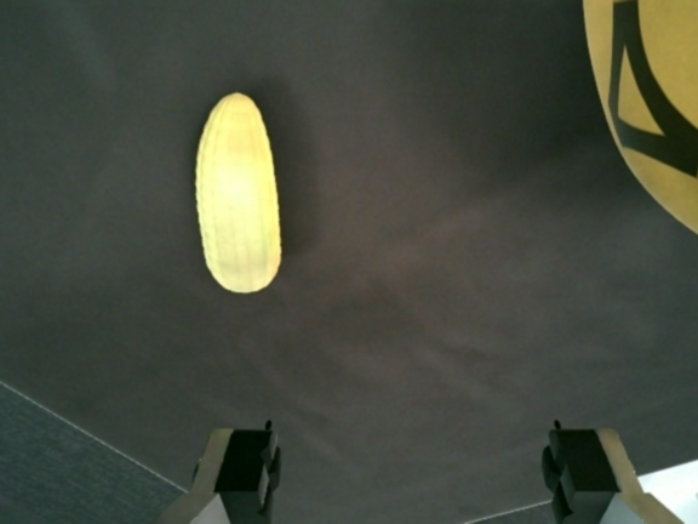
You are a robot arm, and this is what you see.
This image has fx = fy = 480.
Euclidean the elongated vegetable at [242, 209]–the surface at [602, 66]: 5.2 inches.
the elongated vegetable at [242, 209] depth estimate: 7.5 inches.
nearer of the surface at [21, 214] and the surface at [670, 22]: The surface at [670, 22].
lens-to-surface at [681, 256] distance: 8.7 inches.
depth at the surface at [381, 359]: 10.9 inches.
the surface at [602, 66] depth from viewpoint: 4.8 inches.
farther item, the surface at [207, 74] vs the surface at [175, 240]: The surface at [175, 240].
